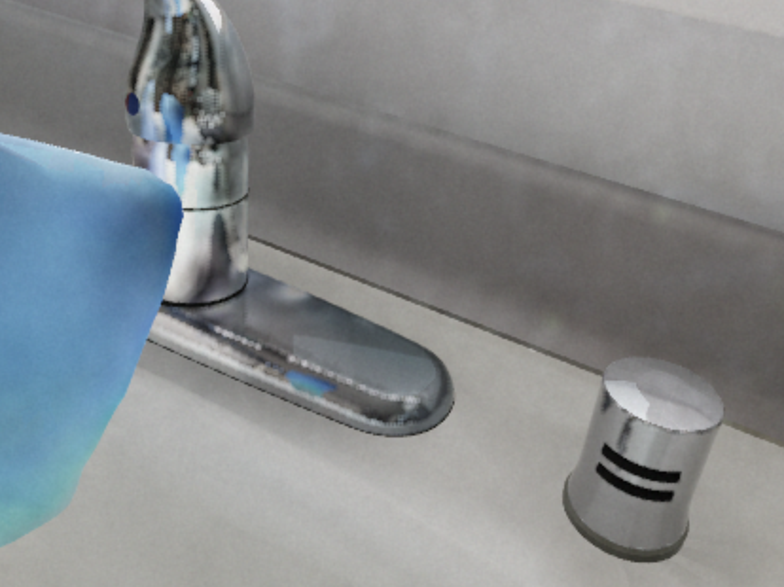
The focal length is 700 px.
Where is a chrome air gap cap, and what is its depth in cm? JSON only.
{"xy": [658, 459], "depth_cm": 21.4}
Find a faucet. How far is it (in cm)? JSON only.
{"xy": [220, 324], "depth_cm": 28.4}
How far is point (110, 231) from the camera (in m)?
0.184
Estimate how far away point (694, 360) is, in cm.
34.3
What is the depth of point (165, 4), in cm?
24.3
